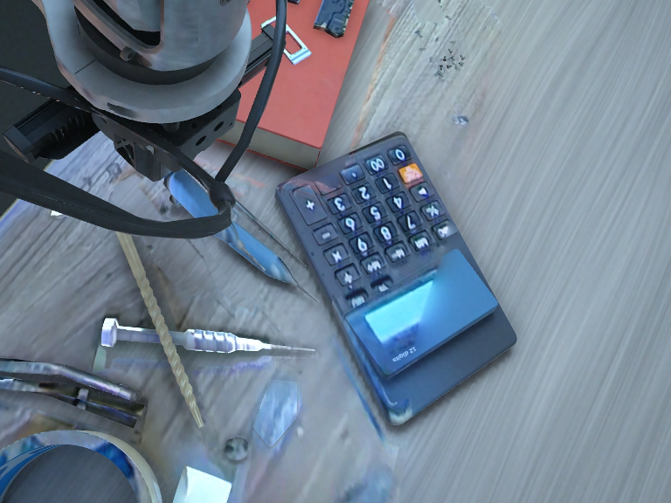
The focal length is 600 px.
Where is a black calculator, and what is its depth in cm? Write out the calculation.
Position in the image: (445, 332)
Opposite edges: (340, 156), (455, 385)
Size in the image = sqrt((455 - 340)^2 + (385 - 156)^2) = 256 px
True size ≈ 16.6 cm
Depth = focal length * true size / size in the image = 600 * 16.6 / 256 = 38.9 cm
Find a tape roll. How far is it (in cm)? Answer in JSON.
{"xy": [144, 485], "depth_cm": 29.0}
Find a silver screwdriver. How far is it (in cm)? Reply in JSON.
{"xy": [221, 342], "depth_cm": 35.4}
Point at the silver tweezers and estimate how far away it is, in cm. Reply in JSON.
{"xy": [103, 386], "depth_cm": 33.9}
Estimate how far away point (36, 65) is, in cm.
68.0
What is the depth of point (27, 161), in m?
0.233
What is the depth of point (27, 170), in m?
0.148
